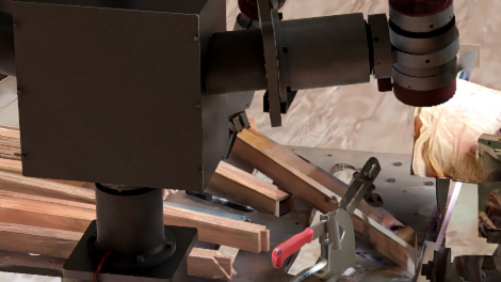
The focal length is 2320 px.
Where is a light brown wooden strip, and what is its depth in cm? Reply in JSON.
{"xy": [230, 177], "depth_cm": 387.3}
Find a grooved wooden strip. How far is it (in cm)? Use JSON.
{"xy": [2, 196], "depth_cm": 380.0}
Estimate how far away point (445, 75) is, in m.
3.352
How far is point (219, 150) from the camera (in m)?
3.430
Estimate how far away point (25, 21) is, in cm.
329.5
